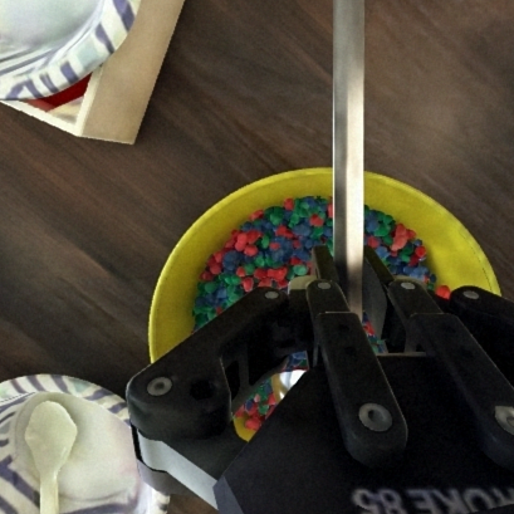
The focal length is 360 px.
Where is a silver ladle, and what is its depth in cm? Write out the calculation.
Pixel: (349, 32)
Endpoints: (333, 114), (362, 114)
Size in pixels = 362 - 333 = 29 px
Actual size ≈ 1.2 cm
Depth = focal length * actual size / size in pixels = 360 * 1.2 / 29 = 14.9 cm
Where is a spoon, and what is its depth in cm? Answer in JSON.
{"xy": [58, 425], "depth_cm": 26.5}
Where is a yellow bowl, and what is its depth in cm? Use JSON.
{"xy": [165, 316], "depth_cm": 18.6}
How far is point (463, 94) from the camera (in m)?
0.217
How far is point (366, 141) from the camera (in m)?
0.225
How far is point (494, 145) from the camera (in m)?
0.221
